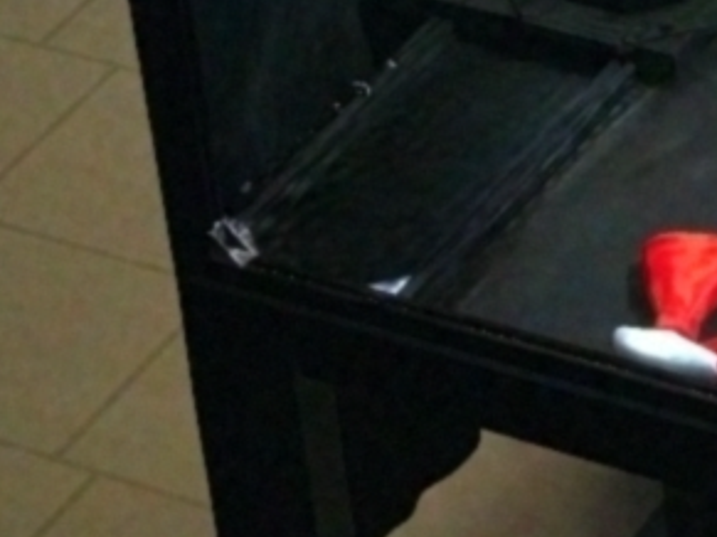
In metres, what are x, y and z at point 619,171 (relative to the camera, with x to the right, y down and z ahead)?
(0.200, -0.075, 3.032)

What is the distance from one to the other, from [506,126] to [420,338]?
0.27 meters

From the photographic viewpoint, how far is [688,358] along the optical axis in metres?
2.80

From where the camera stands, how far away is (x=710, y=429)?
277.4 cm

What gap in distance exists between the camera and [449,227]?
3000 mm

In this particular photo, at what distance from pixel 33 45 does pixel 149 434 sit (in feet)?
2.52

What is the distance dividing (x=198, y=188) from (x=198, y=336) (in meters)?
0.15

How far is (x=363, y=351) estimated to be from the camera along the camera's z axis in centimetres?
292.0

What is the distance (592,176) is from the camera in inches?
119.32

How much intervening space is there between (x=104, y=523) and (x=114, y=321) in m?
0.33

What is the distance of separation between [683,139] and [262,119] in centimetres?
32.9

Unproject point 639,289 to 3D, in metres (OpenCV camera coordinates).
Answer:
(0.207, 0.015, 2.910)

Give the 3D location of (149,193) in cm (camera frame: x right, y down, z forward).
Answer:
(-23.2, -8.3, 440.3)

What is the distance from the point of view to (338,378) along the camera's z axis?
3.00m

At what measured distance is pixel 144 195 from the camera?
4400 millimetres

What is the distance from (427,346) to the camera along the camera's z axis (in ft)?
9.47

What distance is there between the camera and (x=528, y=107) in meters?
3.12
